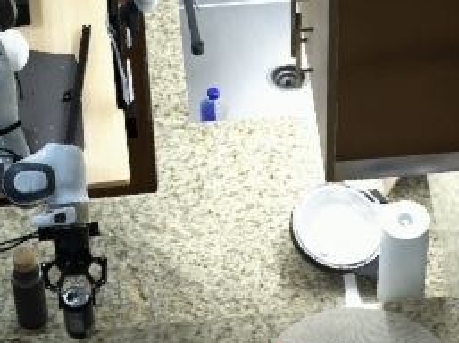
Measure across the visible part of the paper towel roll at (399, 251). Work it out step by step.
Actual size ≈ 10.6 cm
Edges: (378, 250), (426, 253)
Size in pixels = √((426 − 378)² + (253 − 250)²) = 48 px
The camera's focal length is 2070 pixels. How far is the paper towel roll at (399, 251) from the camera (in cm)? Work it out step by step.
Depth = focal length × actual size ÷ size in pixels = 2070 × 10.6 ÷ 48 = 457.1 cm
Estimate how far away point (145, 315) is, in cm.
470.7
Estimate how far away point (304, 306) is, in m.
4.727
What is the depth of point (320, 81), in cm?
412.2
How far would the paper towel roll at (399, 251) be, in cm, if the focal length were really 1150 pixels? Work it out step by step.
Depth = focal length × actual size ÷ size in pixels = 1150 × 10.6 ÷ 48 = 254.0 cm
